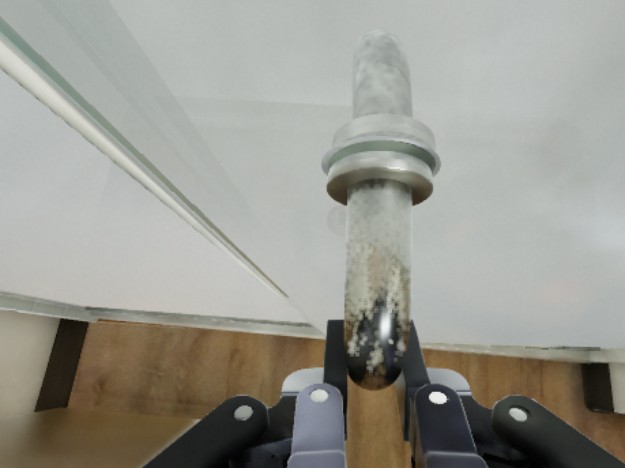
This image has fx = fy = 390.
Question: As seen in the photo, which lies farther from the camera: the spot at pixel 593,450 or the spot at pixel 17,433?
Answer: the spot at pixel 17,433

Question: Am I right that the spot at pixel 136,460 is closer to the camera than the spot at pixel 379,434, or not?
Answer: yes

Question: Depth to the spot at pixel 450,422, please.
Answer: about 92 mm

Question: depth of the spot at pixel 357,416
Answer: about 1157 mm

